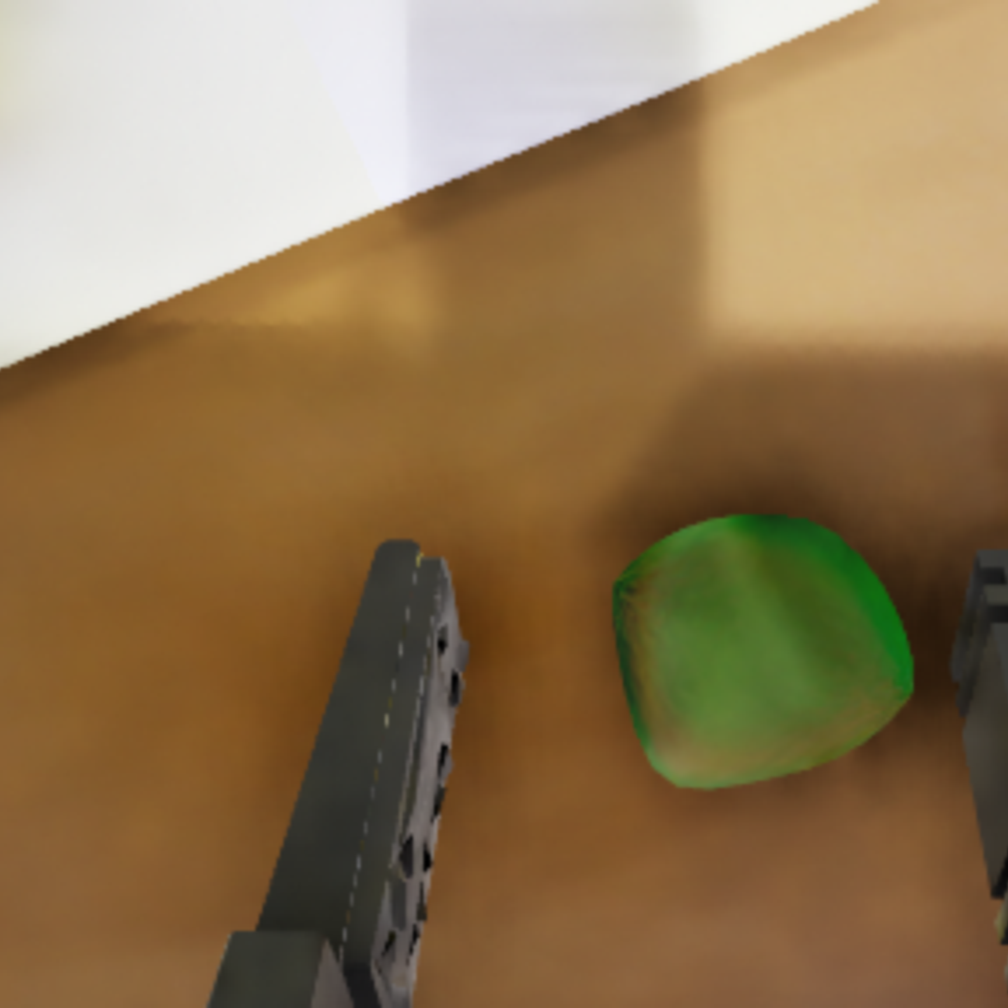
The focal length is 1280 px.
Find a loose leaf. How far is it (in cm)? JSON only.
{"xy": [764, 631], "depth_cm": 12.2}
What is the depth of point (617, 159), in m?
0.132
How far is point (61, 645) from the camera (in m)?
0.132
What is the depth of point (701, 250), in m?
0.132
